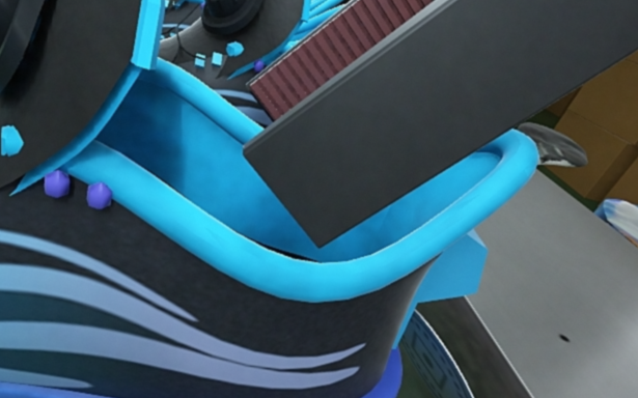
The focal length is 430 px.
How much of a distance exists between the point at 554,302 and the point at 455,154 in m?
0.262

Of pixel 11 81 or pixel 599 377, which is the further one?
pixel 599 377

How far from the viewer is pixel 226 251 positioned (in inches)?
3.38

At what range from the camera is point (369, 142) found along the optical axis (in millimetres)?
72

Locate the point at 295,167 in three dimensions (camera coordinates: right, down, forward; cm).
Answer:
(-0.5, -0.5, 7.2)

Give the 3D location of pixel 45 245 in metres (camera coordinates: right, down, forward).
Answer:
(-0.055, 0.009, 0.079)

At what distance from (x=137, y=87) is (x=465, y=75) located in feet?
0.344

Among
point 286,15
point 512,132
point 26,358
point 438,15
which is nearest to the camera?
point 438,15

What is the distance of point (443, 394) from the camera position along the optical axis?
0.562 feet

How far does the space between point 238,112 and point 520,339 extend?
0.198 m

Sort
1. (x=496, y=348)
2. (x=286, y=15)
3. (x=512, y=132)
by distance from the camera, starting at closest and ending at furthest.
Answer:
(x=512, y=132) < (x=286, y=15) < (x=496, y=348)

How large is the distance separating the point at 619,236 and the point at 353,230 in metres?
0.385

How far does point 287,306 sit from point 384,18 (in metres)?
0.110

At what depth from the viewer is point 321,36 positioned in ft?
0.505

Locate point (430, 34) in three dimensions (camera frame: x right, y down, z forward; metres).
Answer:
(0.016, -0.025, 0.066)

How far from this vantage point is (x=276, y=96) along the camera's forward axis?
159 millimetres

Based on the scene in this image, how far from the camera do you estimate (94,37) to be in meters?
0.065

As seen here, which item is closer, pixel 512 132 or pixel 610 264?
pixel 512 132

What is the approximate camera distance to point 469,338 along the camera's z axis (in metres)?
0.237

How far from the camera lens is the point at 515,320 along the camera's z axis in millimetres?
264

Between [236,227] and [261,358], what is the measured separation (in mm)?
69

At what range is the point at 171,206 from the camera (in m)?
0.081

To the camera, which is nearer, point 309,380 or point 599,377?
point 309,380
